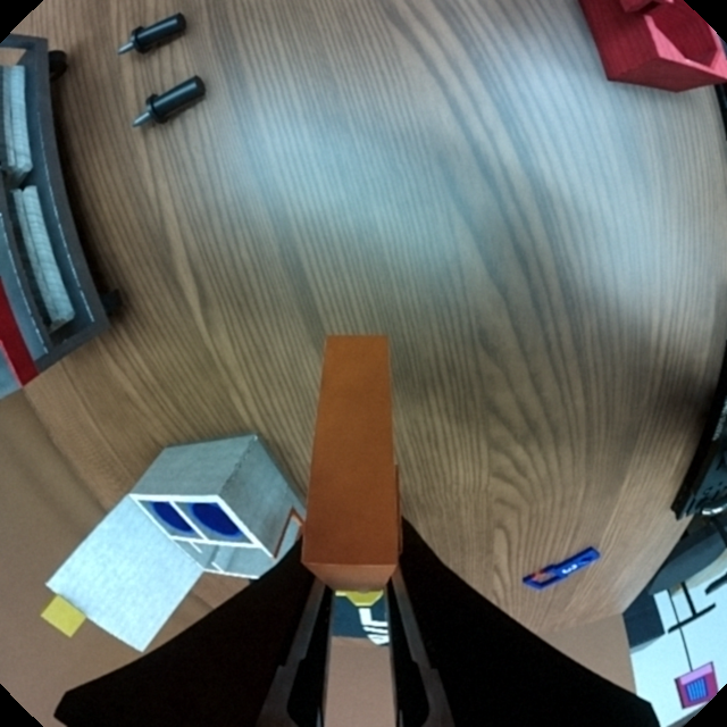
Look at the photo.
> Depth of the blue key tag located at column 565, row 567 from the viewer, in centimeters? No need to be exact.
27 cm
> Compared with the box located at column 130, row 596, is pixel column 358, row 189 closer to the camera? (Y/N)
Y
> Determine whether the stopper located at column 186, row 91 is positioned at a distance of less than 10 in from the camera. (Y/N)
Y
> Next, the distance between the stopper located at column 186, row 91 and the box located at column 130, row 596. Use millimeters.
349 mm
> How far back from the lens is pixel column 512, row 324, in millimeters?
167 mm
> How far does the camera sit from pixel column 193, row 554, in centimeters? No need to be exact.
24 cm
